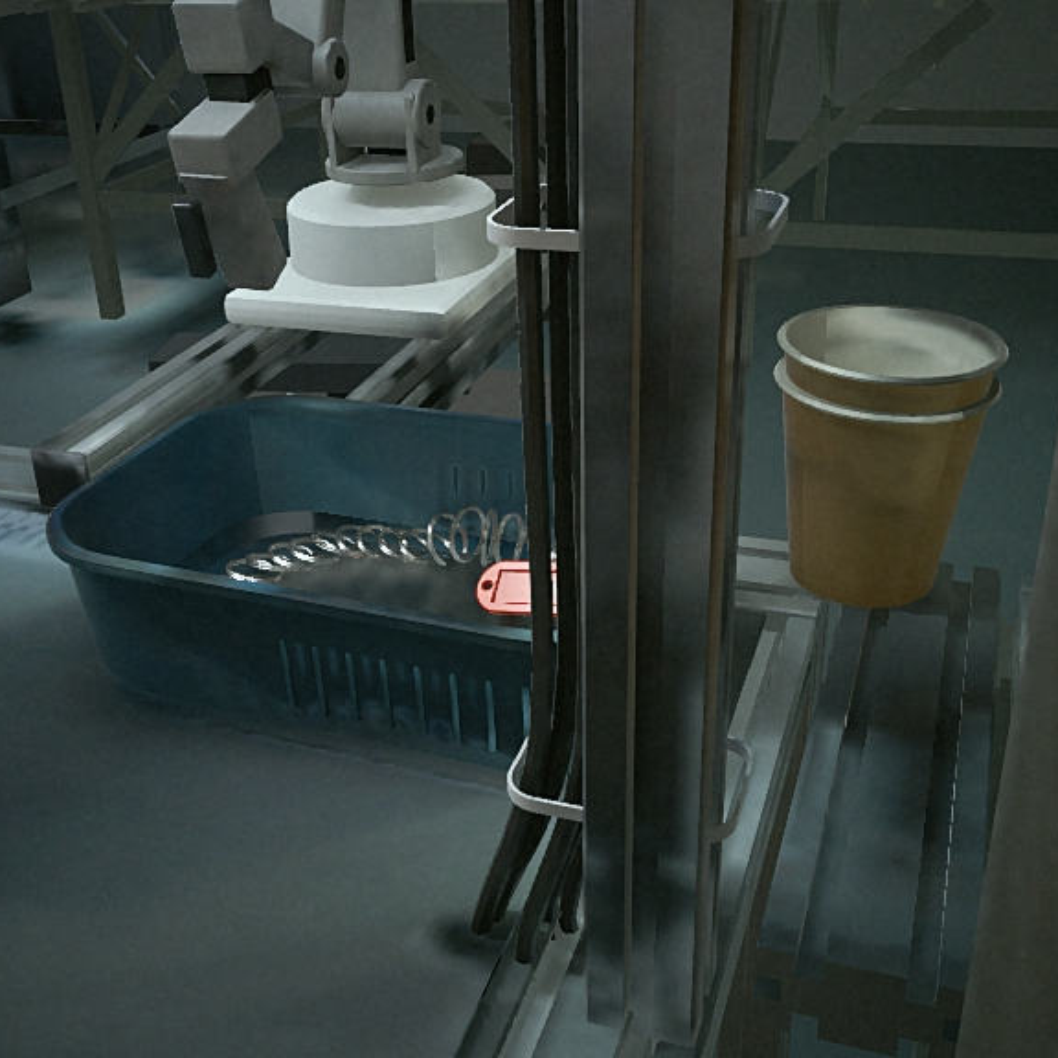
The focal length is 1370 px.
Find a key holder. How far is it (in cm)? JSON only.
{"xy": [340, 572], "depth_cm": 57.1}
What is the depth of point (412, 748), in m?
0.463
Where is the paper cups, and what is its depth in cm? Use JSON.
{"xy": [867, 384], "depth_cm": 49.4}
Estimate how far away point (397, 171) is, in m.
0.775
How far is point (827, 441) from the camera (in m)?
0.514
